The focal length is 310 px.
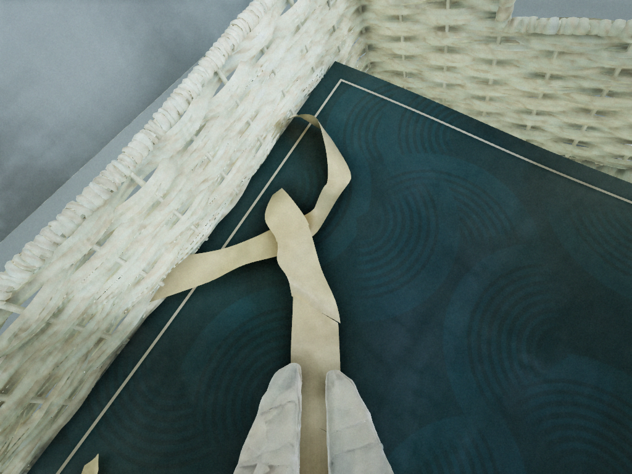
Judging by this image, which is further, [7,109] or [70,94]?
[70,94]

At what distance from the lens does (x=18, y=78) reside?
307 millimetres

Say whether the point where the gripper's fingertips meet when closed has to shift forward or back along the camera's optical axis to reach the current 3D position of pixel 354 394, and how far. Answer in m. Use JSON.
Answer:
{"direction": "back", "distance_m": 0.019}

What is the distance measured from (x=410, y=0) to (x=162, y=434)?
24.0 cm

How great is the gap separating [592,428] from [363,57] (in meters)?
0.226

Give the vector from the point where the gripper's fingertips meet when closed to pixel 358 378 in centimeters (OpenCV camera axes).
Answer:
(1.7, 0.7, 1.9)

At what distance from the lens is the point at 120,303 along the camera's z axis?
0.127 metres

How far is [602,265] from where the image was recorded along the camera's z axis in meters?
0.136

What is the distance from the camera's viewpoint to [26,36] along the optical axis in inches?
11.78

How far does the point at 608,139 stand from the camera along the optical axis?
0.584 ft

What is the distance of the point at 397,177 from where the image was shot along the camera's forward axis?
0.509ft

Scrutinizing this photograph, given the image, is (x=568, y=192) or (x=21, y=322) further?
(x=568, y=192)

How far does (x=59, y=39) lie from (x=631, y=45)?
0.456 m

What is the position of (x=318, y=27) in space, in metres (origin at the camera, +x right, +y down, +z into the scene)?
(0.001, -0.113, 0.167)

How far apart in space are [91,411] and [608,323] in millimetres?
214

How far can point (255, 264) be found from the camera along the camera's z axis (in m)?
0.145

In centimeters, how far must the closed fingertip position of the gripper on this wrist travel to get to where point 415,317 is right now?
5.2

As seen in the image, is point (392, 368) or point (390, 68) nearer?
point (392, 368)

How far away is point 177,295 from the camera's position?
0.142 metres

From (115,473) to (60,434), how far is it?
2.8cm

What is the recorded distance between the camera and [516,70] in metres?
0.171

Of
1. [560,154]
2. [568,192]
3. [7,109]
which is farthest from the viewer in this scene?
[7,109]

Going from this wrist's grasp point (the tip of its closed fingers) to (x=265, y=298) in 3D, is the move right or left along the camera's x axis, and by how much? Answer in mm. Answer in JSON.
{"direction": "left", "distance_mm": 23}

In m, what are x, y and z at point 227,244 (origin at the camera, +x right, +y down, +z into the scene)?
(-0.043, 0.003, 0.149)

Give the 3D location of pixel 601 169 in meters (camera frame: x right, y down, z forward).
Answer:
(0.176, -0.042, 0.191)

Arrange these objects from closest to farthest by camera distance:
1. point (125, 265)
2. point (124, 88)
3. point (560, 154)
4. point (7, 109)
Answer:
point (125, 265)
point (560, 154)
point (7, 109)
point (124, 88)

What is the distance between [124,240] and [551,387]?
0.573ft
